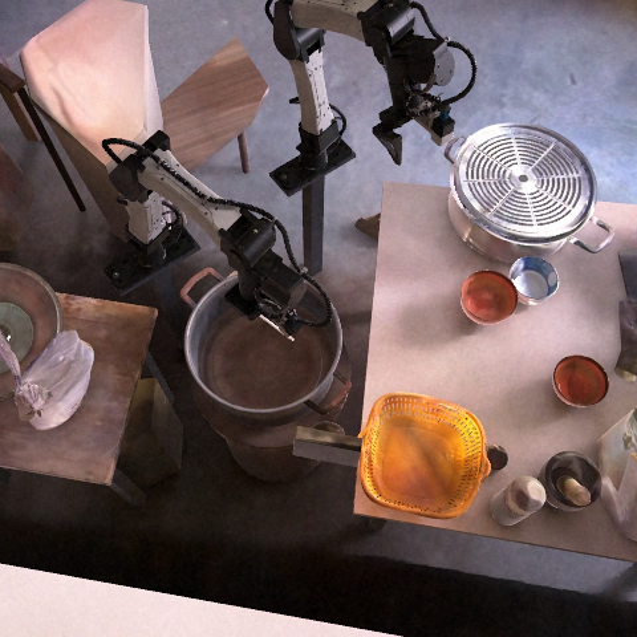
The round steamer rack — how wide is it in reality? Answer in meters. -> 0.30
